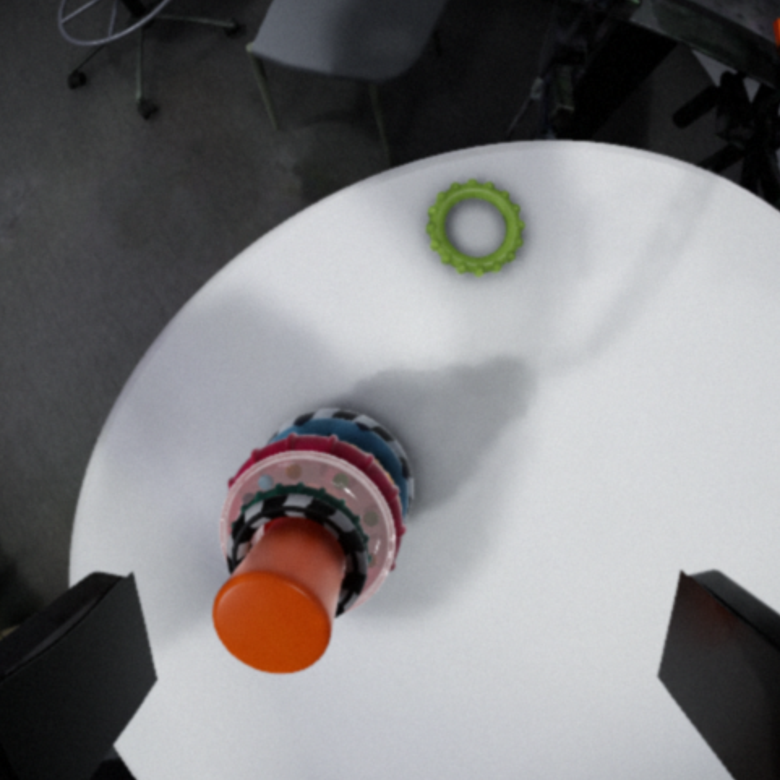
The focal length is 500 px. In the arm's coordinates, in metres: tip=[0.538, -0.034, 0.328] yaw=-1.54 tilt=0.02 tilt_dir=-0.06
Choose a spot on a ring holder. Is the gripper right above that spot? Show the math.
Ring holder: at (270, 594)
Spot straight below the gripper: (397, 420)
Gap right in the picture ≈ -0.041 m
Gap up in the picture ≈ -0.032 m
Picture right, in the arm's axes = (cos(yaw), sin(yaw)) = (cos(-1.54), sin(-1.54)) = (0.031, -1.000)
Picture up, in the arm's axes = (-sin(yaw), cos(yaw)) = (1.000, 0.031)
Move = gap right × picture right + gap up × picture up = -0.041 × (0.031, -1.000) + (-0.032) × (1.000, 0.031) = (-0.033, 0.040) m
New position = tip + move = (0.538, -0.034) + (-0.033, 0.040) = (0.505, 0.006) m
Length of the move = √((-0.033)² + 0.040²) = 0.052 m
Lined up (within 0.02 m)? 0.052 ≥ 0.02, so no
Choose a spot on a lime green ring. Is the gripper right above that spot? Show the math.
Lime green ring: at (459, 265)
Spot straight below the gripper: (397, 420)
Gap right in the picture ≈ 0.041 m
Gap up in the picture ≈ 0.102 m
Picture right, in the arm's axes = (cos(yaw), sin(yaw)) = (cos(-1.54), sin(-1.54)) = (0.031, -1.000)
Picture up, in the arm's axes = (-sin(yaw), cos(yaw)) = (1.000, 0.031)
Move = gap right × picture right + gap up × picture up = 0.041 × (0.031, -1.000) + 0.102 × (1.000, 0.031) = (0.103, -0.038) m
New position = tip + move = (0.538, -0.034) + (0.103, -0.038) = (0.641, -0.072) m
Length of the move = √(0.103² + (-0.038)²) = 0.110 m
Lined up (within 0.02 m)? 0.110 ≥ 0.02, so no
